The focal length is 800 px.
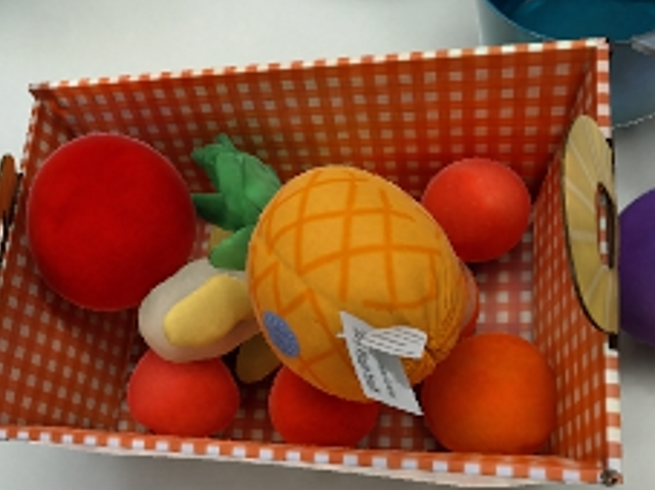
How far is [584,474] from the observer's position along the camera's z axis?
0.274 m

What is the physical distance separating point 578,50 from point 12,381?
0.921 ft

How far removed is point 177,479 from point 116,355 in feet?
0.239

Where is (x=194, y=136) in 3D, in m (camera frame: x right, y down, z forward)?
(-0.068, -0.054, 0.406)

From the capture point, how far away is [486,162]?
0.385 meters

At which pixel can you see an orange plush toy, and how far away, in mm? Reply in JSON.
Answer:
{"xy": [396, 295], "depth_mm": 291}

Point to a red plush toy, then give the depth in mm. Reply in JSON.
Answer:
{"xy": [99, 214], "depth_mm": 334}

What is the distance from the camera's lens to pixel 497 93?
1.197ft

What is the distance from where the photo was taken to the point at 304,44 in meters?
0.503

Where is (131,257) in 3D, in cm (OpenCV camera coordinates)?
(-8.6, 0.6, 34.2)

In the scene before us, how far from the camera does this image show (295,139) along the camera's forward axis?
0.400 meters

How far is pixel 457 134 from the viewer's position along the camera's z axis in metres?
0.385

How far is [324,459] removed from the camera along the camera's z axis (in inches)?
11.47

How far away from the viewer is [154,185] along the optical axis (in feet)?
1.146
